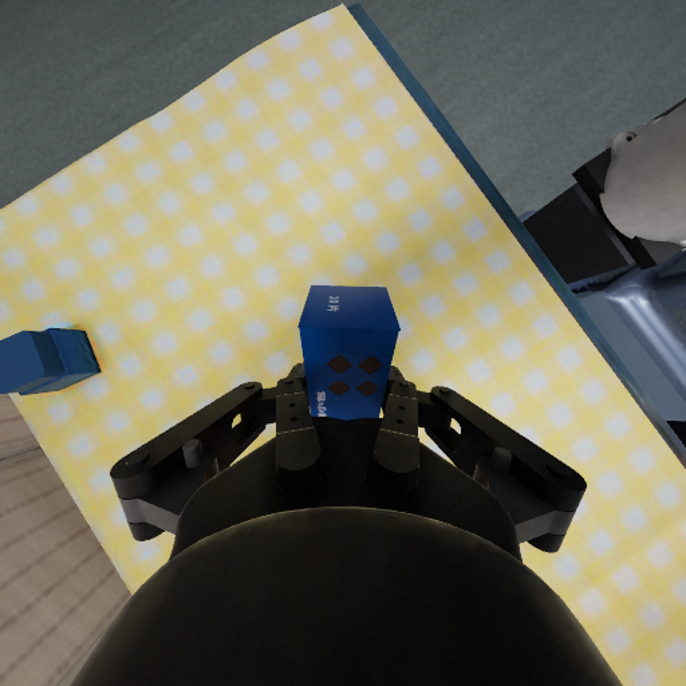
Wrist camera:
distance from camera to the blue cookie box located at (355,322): 101 millimeters
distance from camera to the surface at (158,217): 315 millimeters
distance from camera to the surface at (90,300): 310 millimeters
